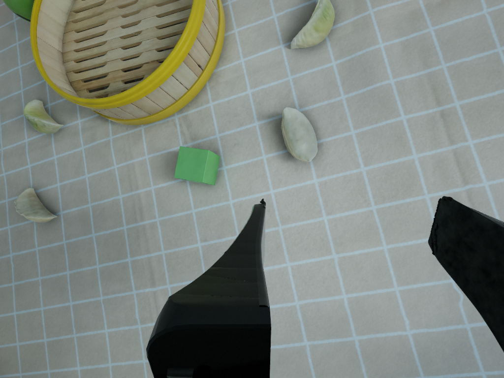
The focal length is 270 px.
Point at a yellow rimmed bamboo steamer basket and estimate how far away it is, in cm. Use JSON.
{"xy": [153, 97], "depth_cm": 29.1}
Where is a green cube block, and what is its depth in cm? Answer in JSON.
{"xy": [200, 163], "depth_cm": 28.0}
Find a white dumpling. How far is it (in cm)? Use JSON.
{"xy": [304, 136], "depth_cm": 27.3}
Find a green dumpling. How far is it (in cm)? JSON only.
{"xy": [314, 32], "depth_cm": 27.8}
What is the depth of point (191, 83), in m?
0.309
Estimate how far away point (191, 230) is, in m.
0.313
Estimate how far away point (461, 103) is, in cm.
25.3
